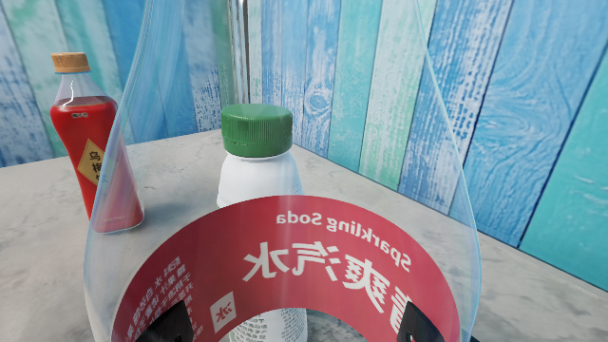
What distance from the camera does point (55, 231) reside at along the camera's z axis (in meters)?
0.377

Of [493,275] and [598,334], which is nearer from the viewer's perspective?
[598,334]

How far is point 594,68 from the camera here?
11.30 inches

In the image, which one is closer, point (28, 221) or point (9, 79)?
point (28, 221)

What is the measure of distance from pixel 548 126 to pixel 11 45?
2.939 feet

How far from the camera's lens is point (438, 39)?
0.400 metres

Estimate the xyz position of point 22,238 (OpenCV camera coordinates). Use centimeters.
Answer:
(-35.9, 8.7, 36.2)

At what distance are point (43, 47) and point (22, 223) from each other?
1.309 feet

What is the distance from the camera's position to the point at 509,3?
1.079 feet

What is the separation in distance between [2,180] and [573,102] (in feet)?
2.785

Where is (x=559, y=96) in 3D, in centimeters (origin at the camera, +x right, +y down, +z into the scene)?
(28.0, -8.2, 31.2)

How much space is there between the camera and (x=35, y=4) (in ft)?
1.806

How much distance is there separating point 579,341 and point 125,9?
904 mm

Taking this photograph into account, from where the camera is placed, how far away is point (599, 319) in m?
0.270

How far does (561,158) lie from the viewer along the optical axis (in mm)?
322

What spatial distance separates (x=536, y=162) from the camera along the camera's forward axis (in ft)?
1.120

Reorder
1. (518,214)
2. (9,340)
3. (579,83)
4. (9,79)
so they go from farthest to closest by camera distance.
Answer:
(9,79), (518,214), (579,83), (9,340)
